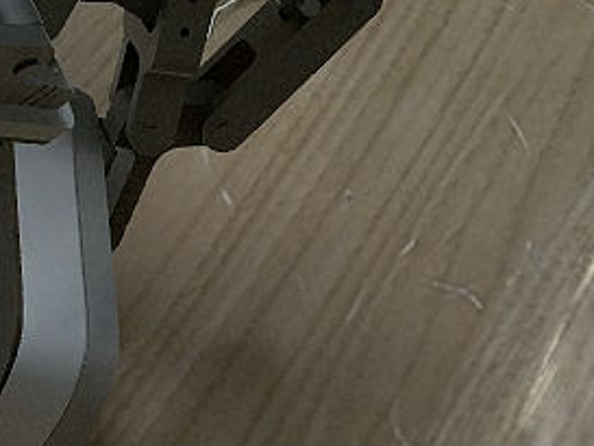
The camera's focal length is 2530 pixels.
viewer distance to the point at (99, 42) (centimetres) = 76
viewer distance to the rounded rectangular slab at (9, 388) (centimetres) = 59
viewer distance to the point at (542, 107) (centimetres) = 77
viewer distance to the point at (370, 327) (centimetres) = 69
viewer distance to the point at (492, 201) (centimetres) = 74
